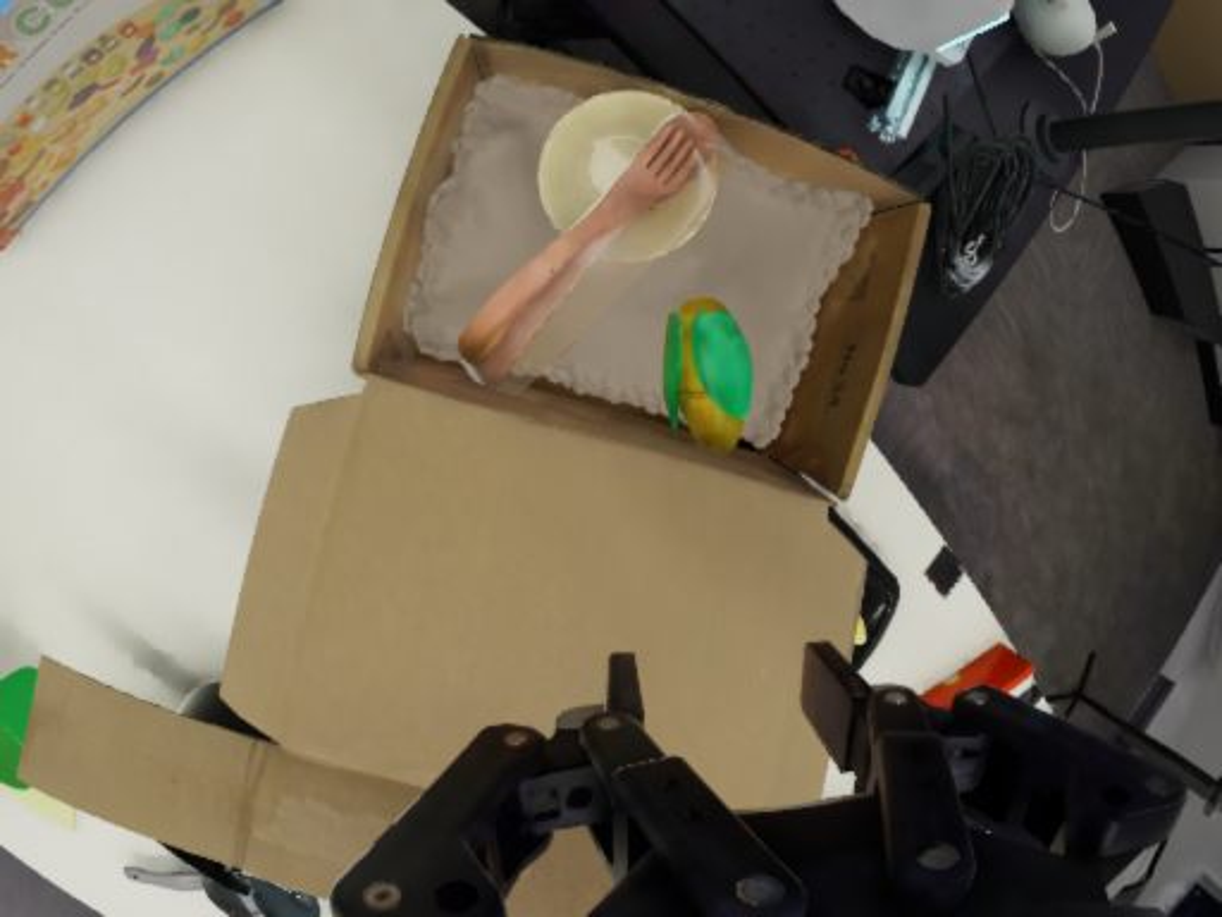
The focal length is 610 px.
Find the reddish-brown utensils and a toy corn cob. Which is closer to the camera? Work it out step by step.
Reddish-brown utensils: pixel (667, 199), depth ≈ 24.9 cm
Toy corn cob: pixel (707, 388), depth ≈ 29.7 cm
Comparison: 24.9 < 29.7
Closer to the camera: reddish-brown utensils
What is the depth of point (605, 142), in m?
0.276
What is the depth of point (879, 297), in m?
0.277
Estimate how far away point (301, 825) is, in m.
0.193
